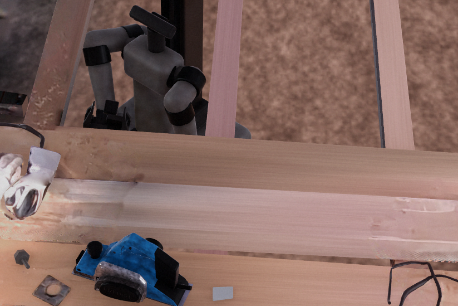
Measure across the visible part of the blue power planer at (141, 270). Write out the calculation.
True size: about 28.4 cm
Opposite edges: (80, 252), (192, 286)
Apparent size = sqrt((192 - 80)^2 + (286 - 252)^2) = 117 px
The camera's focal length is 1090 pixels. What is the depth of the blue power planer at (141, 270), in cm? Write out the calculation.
Distance = focal length * true size / apparent size = 1090 * 28.4 / 117 = 264.6 cm
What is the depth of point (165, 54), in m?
3.635
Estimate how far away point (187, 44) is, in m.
3.712
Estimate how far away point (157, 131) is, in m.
3.848
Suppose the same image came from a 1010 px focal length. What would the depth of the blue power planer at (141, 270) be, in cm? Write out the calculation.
Distance = focal length * true size / apparent size = 1010 * 28.4 / 117 = 245.2 cm
